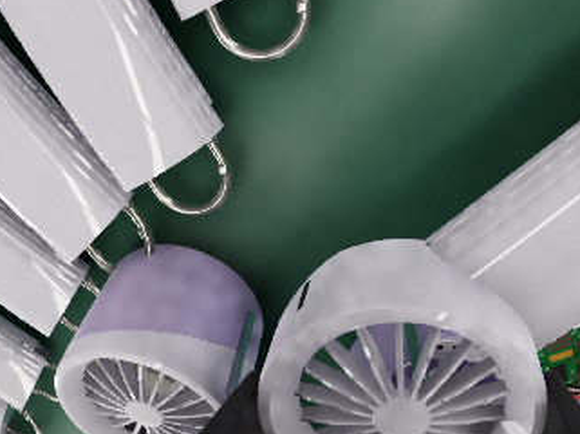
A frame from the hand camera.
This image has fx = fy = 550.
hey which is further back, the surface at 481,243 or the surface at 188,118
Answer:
the surface at 188,118
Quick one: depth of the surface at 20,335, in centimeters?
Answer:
around 22.8 centimeters
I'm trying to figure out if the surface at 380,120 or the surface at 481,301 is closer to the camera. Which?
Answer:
the surface at 481,301
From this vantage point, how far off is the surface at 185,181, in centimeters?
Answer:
around 18.8 centimeters
